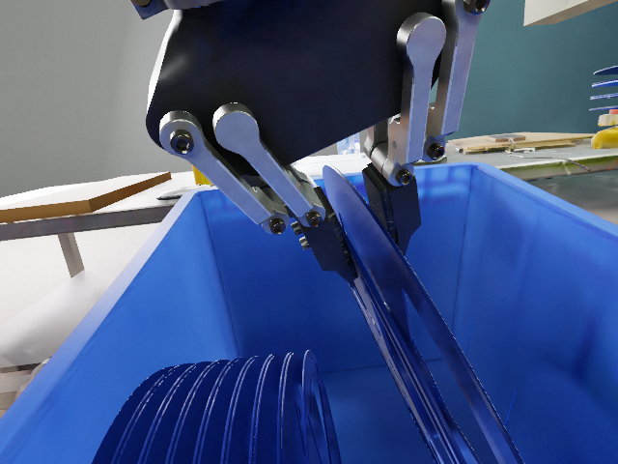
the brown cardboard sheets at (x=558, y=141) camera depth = 0.882 metres.
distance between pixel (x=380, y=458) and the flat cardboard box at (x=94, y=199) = 0.676 metres.
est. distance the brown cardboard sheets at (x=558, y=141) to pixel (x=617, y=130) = 0.131 metres.
